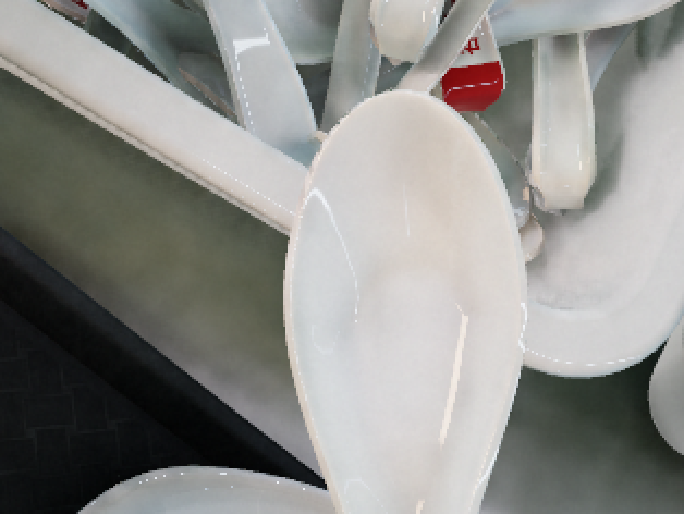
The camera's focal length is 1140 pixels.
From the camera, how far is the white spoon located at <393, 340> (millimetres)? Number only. 194
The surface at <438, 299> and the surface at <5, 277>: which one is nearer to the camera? surface at <438, 299>
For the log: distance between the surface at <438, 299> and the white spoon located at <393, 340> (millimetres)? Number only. 11
